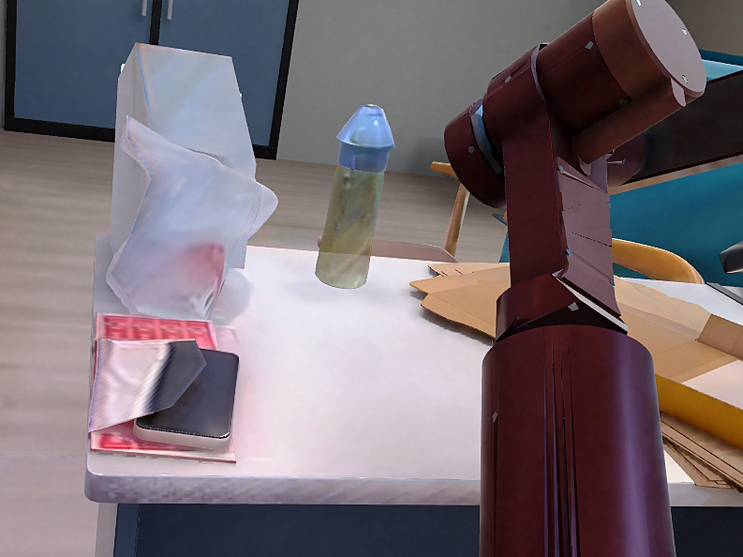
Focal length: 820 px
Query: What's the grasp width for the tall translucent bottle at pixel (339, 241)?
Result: 61mm
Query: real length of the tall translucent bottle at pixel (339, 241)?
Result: 148mm
